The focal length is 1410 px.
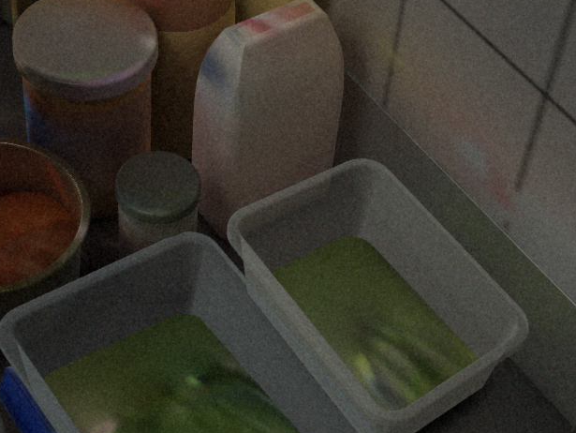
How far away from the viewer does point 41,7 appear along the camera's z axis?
108.9cm

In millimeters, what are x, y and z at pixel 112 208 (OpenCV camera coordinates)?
(-144, -7, 1154)

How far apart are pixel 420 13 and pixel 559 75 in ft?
0.473

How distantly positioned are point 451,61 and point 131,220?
26.2 centimetres

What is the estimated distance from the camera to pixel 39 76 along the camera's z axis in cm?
104.1

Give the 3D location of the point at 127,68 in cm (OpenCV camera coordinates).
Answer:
(-12.0, -11.0, 105.1)

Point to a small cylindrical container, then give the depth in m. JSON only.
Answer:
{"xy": [156, 205], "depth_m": 1.030}

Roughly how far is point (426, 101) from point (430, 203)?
90 millimetres

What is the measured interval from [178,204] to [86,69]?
12.3cm

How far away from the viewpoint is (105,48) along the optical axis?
106.4 centimetres

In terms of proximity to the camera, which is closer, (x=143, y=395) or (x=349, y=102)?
(x=143, y=395)

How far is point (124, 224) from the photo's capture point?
1.055 metres

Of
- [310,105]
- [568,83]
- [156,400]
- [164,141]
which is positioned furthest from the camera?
[164,141]

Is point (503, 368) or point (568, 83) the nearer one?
point (568, 83)

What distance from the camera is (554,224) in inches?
38.89

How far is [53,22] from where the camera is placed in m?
1.078

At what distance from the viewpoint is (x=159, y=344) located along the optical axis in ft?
3.459

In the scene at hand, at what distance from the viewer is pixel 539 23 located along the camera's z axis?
0.915 metres
